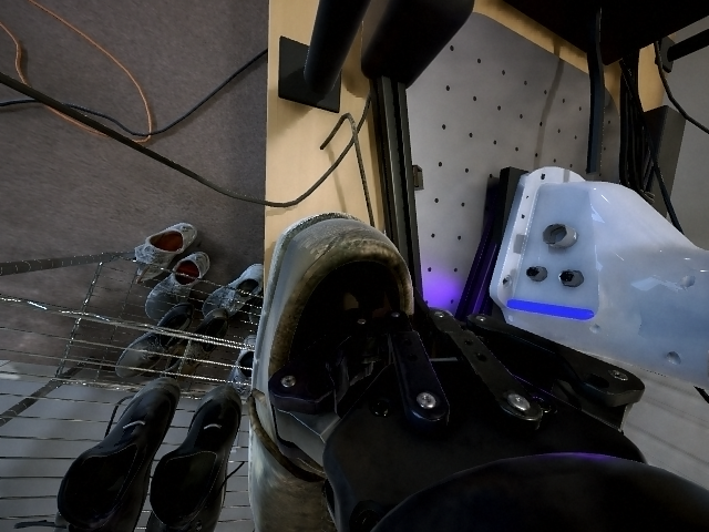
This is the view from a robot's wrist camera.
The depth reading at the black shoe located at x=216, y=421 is 13.6 inches.
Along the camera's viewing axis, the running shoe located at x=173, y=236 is 32.2 inches out.
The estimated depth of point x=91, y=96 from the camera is 28.7 inches.
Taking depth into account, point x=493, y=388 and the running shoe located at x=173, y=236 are 40.1 inches apart.
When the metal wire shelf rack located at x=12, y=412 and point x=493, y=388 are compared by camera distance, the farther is the metal wire shelf rack located at x=12, y=412.
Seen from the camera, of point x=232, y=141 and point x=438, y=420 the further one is point x=232, y=141.
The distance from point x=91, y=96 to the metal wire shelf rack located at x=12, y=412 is 35.0 inches.
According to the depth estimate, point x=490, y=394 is 2.8 inches from the camera.
